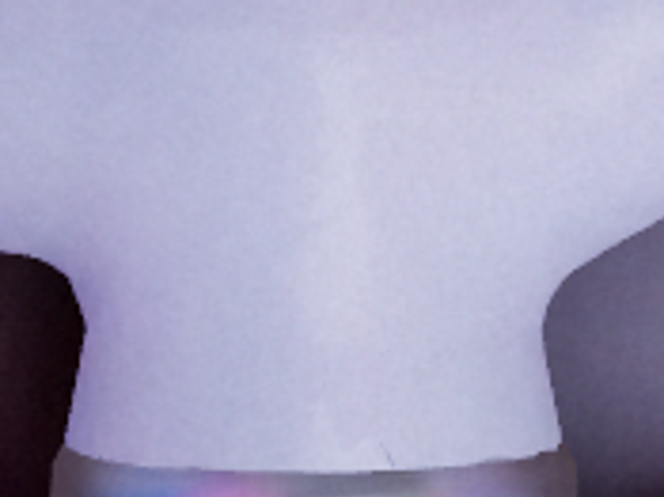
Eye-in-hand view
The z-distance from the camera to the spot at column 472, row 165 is 13cm.
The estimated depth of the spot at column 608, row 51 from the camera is 13cm.
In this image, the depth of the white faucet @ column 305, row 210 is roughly 13cm.
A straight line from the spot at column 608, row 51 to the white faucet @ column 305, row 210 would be 2cm long.
